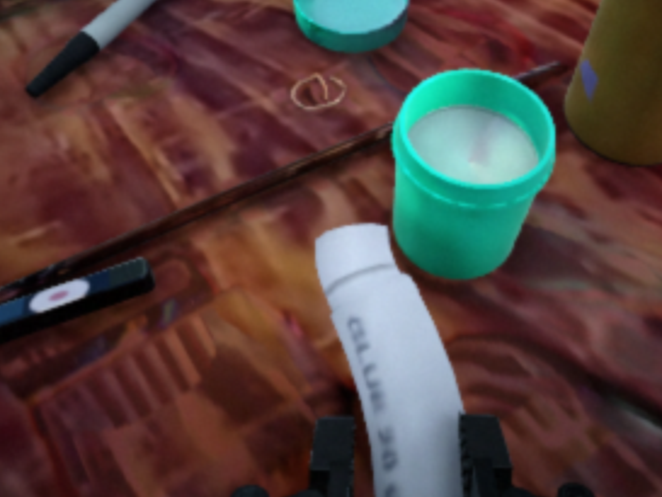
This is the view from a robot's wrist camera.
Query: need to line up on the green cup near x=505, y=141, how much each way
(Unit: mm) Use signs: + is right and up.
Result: +47, +29
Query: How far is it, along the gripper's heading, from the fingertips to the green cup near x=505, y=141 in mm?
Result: 144
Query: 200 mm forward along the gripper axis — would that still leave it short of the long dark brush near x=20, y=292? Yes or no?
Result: no
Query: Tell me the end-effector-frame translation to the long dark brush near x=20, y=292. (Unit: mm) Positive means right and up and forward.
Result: -153, -30, +123
